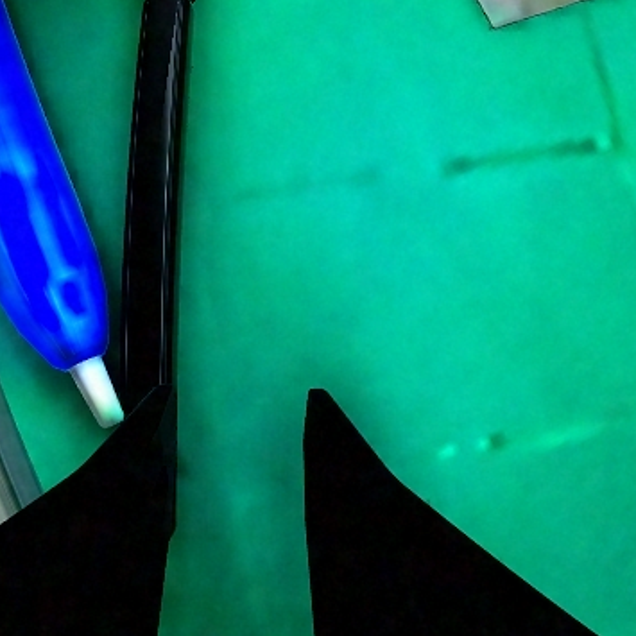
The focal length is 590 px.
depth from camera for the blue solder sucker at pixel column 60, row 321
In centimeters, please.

11.2 centimeters

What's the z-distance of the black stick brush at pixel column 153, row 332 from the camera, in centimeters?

12.7 centimeters

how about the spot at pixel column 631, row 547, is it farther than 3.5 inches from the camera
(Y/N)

Y

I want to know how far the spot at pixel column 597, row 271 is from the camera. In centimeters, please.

13.5 centimeters

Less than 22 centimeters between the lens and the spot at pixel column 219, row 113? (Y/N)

Y

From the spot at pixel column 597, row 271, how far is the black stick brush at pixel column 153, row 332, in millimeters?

106 millimeters

